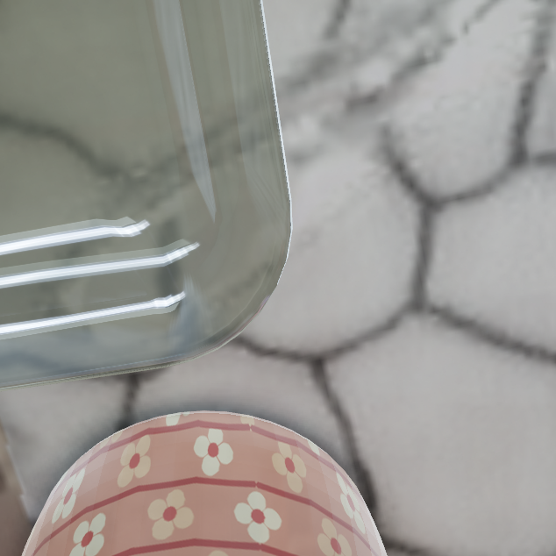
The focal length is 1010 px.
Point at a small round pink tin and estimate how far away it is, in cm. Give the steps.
Pixel: (283, 474)
Edges: (37, 520), (373, 520)
Span in pixels = 373 - 37 = 336 px
True span ~ 3.7 cm
Distance from the camera = focal length * true span / span in pixels = 1010 * 3.7 / 336 = 11.1 cm
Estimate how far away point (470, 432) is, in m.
0.125
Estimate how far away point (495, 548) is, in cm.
13.1
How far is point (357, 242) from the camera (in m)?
0.115
